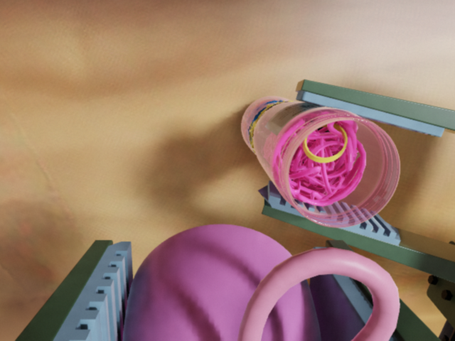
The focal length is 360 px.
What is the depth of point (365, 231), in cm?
12.3
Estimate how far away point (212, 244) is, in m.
0.063
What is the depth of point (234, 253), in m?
0.061
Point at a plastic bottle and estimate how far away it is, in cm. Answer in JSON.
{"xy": [384, 167], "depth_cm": 11.1}
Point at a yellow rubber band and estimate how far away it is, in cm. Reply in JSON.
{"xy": [338, 127], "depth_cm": 12.5}
